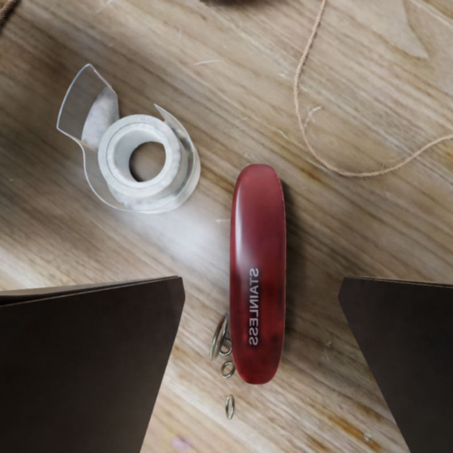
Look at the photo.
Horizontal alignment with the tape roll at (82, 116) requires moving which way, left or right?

Left.

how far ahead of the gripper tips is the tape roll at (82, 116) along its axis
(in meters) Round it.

About 0.09m.

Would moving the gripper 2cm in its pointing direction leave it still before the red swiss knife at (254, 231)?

Yes.

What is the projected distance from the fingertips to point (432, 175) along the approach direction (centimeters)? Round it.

About 8cm.

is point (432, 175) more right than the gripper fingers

Yes.

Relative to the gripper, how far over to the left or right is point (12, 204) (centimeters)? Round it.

15cm to the left.

